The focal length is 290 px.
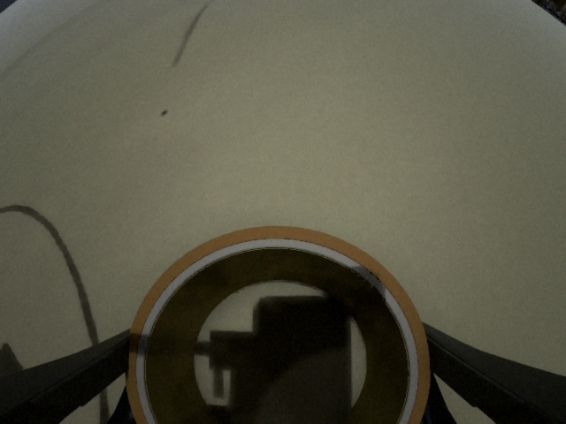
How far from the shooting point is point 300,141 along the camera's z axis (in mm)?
159

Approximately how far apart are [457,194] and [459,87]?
0.343ft

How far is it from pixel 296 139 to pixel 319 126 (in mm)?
17

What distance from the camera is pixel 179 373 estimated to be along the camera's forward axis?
0.093m

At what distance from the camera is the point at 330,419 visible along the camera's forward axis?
10.1 centimetres

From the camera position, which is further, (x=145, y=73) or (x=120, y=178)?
(x=145, y=73)

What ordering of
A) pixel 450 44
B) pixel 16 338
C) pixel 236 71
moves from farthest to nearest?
pixel 450 44, pixel 236 71, pixel 16 338

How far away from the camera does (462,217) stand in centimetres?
13.7

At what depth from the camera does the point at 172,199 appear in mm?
146

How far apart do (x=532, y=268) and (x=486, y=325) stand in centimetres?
5.1

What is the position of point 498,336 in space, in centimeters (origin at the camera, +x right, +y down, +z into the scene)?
(11.2, 6.4, 10.9)

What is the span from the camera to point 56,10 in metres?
0.327

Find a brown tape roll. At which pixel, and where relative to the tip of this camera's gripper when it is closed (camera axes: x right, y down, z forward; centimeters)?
[378,296], offset (3.0, -2.0, -1.3)

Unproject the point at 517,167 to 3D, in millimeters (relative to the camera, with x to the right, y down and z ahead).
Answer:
(163, -31, 151)

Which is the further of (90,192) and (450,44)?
(450,44)

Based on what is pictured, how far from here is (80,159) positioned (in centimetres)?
16.2

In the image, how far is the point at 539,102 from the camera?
181 mm

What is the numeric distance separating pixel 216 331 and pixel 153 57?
220 mm
